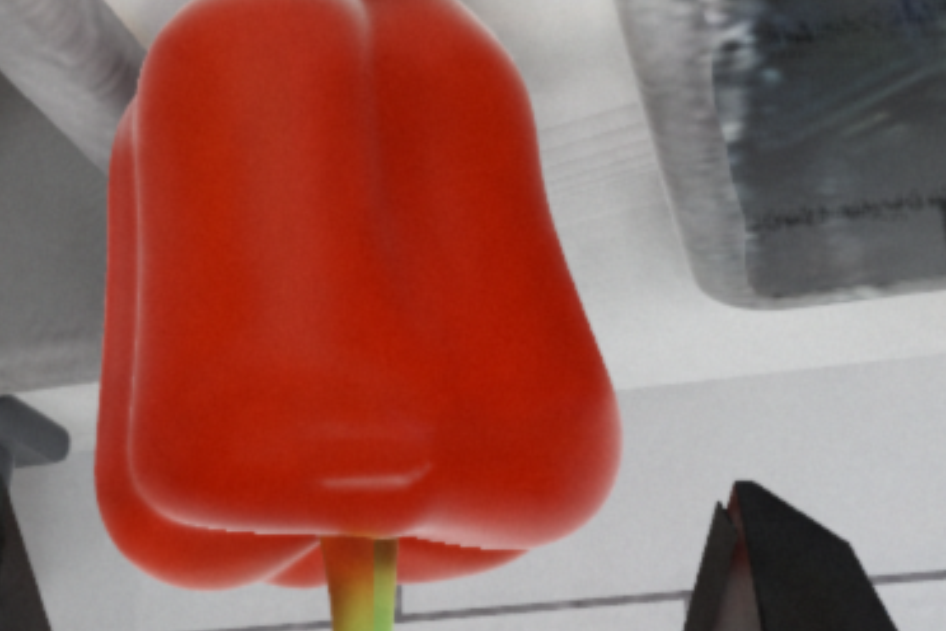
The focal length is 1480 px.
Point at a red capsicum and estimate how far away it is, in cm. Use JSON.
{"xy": [357, 329], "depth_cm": 11.6}
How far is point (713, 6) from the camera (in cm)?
14.6
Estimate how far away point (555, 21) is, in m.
0.155
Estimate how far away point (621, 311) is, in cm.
22.5
